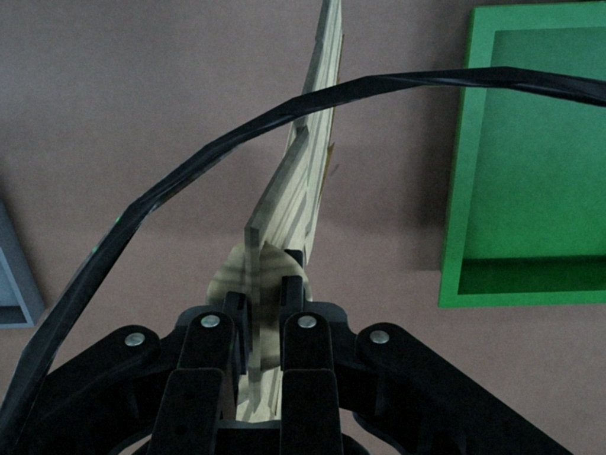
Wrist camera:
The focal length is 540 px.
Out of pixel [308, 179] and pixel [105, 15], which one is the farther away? pixel [105, 15]
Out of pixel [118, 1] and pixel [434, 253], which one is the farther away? pixel [434, 253]
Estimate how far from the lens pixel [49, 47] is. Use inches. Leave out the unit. 23.7
